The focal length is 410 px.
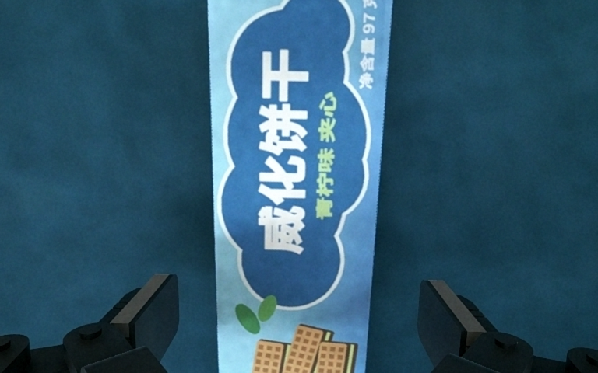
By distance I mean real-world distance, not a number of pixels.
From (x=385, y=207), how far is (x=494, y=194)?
4.7 centimetres

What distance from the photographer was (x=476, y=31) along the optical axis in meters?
0.167

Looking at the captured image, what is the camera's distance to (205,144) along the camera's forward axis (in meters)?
0.175

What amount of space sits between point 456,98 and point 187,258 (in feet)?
0.444

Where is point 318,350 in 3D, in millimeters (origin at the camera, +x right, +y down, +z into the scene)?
(7, 56, 142)

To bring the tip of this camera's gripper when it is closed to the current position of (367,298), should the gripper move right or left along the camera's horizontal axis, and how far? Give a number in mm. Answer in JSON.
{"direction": "right", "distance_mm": 23}

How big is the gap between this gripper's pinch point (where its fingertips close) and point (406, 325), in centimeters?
6.7

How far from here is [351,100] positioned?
0.418 ft

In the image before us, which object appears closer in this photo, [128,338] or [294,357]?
[128,338]

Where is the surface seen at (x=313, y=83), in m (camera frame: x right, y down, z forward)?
(0.004, -0.032, 0.126)

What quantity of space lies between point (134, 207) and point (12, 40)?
0.084 meters

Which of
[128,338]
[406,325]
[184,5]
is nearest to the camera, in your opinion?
[128,338]

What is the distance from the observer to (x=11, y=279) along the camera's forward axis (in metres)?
0.186

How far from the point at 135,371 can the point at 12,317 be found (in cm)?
15.2

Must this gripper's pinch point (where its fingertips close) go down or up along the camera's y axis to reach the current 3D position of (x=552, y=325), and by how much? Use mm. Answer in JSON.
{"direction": "down", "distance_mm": 24}

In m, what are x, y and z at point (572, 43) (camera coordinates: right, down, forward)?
(0.112, -0.059, 0.168)

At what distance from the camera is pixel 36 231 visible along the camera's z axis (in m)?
0.182

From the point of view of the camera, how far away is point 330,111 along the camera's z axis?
128mm

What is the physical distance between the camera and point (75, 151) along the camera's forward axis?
0.176 meters

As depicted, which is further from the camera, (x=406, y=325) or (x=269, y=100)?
(x=406, y=325)

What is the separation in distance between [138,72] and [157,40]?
1.5cm

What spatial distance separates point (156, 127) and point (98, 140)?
26 millimetres

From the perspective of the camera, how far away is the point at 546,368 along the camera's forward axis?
0.323 ft

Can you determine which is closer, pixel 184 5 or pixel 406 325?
pixel 184 5

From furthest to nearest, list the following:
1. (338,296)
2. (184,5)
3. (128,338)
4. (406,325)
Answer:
(406,325) → (184,5) → (338,296) → (128,338)

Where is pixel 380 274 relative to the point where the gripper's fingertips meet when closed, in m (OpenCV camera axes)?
(0.037, 0.000, 0.034)

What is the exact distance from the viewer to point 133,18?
16.7 cm
